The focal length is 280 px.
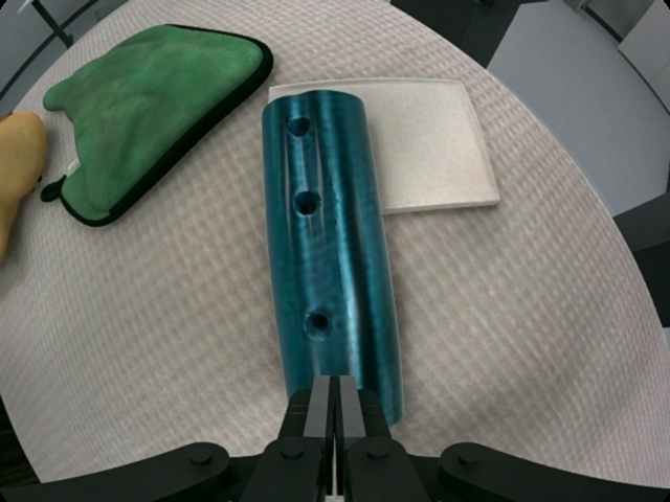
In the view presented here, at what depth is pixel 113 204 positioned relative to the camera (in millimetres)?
151

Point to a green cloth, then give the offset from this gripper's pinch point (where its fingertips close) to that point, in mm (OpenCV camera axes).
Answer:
[178,73], offset (-121, -189, 82)

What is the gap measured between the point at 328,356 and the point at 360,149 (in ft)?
0.320

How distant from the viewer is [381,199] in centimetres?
14.9

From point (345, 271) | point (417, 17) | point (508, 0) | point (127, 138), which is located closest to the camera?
point (345, 271)

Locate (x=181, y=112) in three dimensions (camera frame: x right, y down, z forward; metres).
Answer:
(-0.103, -0.094, 0.157)

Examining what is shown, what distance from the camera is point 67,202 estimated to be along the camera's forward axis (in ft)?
0.520

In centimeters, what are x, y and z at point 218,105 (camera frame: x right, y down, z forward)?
(-7.8, -9.8, 16.2)

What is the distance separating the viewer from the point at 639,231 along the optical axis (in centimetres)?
23.4

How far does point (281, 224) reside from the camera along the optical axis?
126 millimetres

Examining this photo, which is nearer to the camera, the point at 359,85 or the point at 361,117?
the point at 361,117

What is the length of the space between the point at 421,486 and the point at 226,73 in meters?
0.228

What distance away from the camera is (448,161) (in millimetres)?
154

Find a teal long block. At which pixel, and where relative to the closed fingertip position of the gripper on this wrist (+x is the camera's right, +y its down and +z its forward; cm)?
(317,300), offset (-0.7, -3.1, 3.5)

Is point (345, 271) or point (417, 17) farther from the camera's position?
point (417, 17)

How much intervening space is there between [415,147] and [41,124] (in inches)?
13.44

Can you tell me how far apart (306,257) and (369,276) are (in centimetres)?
2.8

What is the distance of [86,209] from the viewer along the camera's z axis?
0.505ft

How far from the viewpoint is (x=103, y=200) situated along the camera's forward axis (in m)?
0.147
